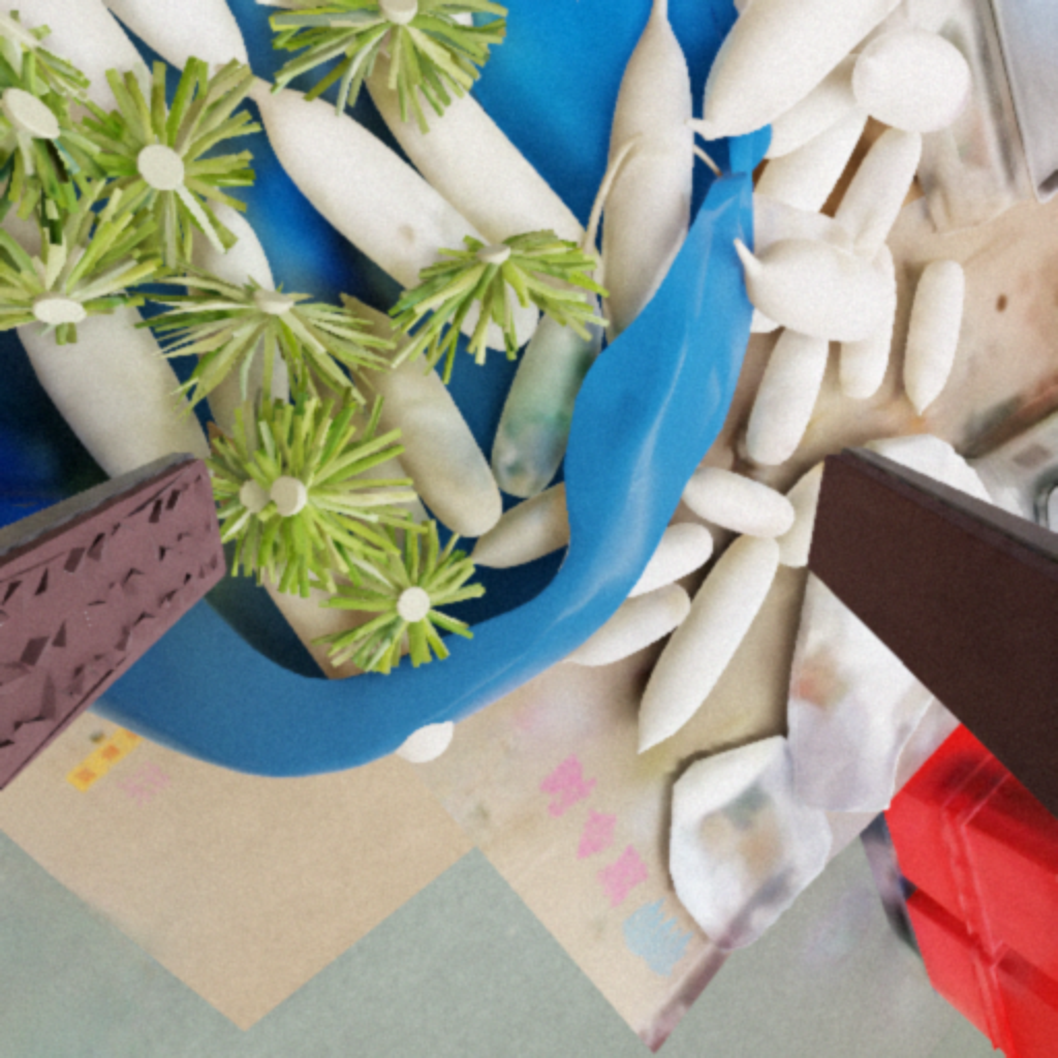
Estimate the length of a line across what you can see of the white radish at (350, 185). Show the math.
Real span ≈ 6.0 cm
Endpoints: (323, 214), (387, 146)
Span in pixels = √((387 − 323)² + (214 − 146)²) = 93 px
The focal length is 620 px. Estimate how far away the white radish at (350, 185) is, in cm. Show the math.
Distance = focal length × real span ÷ span in pixels = 620 × 6.0 ÷ 93 = 40.0 cm
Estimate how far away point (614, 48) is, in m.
0.430
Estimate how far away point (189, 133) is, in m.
0.344
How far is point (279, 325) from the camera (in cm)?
37.0
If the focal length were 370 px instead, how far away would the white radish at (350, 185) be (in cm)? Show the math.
Distance = focal length × real span ÷ span in pixels = 370 × 6.0 ÷ 93 = 23.9 cm
